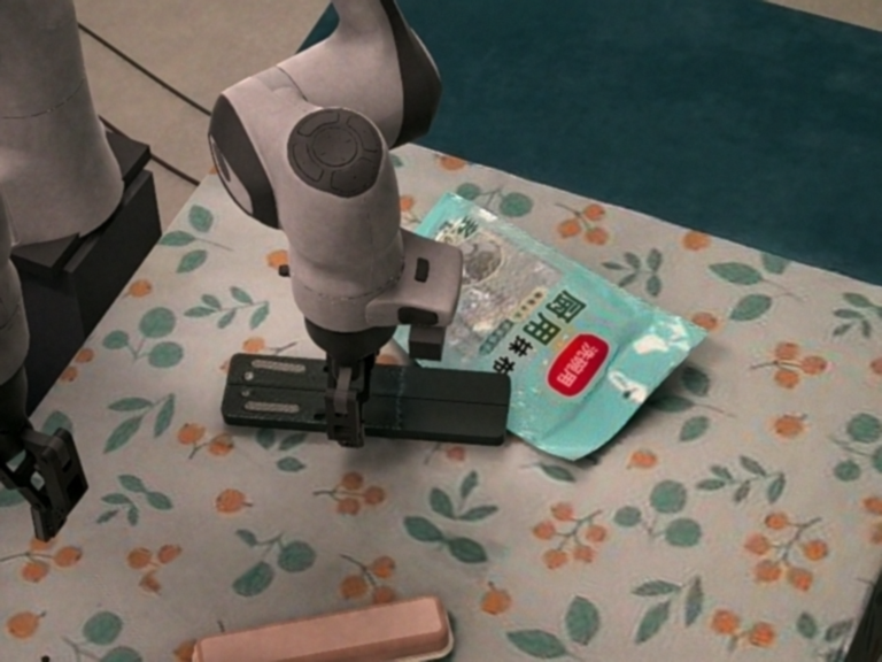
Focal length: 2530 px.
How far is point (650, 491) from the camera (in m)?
2.041
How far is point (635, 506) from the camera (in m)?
2.031
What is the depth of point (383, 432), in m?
2.079
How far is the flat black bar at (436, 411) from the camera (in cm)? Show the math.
True size ≈ 6.4 cm
Edge pixels: (434, 441), (440, 367)
Size in the image = sqrt((440 - 434)^2 + (441 - 367)^2) = 74 px
Distance = focal length * true size / size in the image = 2530 * 6.4 / 74 = 218.8 cm
